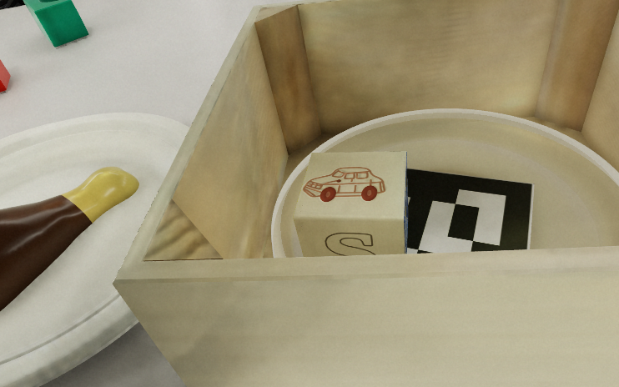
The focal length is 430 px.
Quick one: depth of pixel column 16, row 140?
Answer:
Approximately 0.212 m.
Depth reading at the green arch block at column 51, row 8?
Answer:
Approximately 0.351 m.
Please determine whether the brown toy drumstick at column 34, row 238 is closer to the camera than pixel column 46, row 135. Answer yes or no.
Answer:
Yes.
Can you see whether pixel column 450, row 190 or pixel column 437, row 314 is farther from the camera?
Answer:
Pixel column 450, row 190.
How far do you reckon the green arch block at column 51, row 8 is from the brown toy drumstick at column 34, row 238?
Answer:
Approximately 0.273 m.
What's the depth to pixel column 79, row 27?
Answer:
Approximately 0.369 m.
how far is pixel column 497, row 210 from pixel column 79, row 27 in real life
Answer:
Approximately 0.371 m.
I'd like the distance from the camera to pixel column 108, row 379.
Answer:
Approximately 0.130 m.
